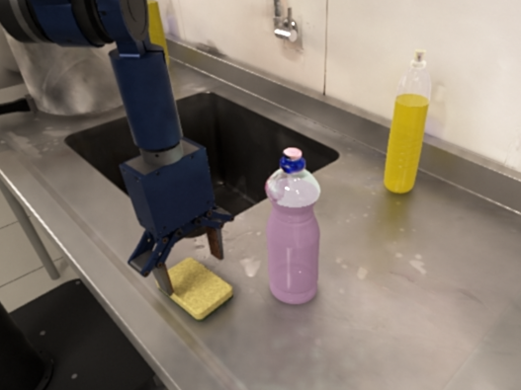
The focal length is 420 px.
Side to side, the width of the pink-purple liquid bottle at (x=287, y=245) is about 6.7 cm.
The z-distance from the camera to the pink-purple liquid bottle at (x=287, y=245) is 49.6 cm.
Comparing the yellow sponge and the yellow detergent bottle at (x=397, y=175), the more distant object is the yellow detergent bottle.
